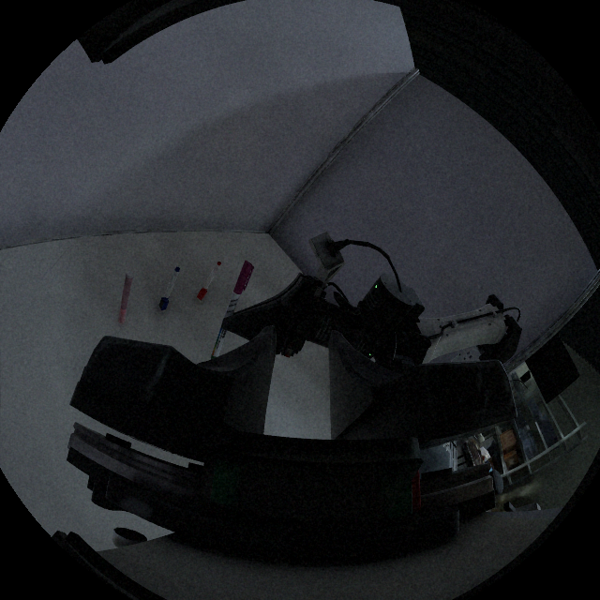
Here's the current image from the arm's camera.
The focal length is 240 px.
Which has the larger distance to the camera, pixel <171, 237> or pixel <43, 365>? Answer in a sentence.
Ranking pixel <171, 237> and pixel <43, 365> by depth, the farther comes out as pixel <171, 237>.
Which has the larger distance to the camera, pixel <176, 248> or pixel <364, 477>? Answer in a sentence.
Ranking pixel <176, 248> and pixel <364, 477> by depth, the farther comes out as pixel <176, 248>.
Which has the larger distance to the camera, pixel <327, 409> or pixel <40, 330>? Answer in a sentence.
Ranking pixel <327, 409> and pixel <40, 330> by depth, the farther comes out as pixel <327, 409>.
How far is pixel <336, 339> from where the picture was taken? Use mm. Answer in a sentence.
As far as I can tell, pixel <336, 339> is 122mm from the camera.
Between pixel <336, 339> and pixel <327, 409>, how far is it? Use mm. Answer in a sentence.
distance from pixel <327, 409> to pixel <336, 339> is roughly 458mm
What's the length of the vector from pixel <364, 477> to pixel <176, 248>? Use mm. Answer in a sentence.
Going straight from pixel <364, 477> to pixel <176, 248> covers 620mm.
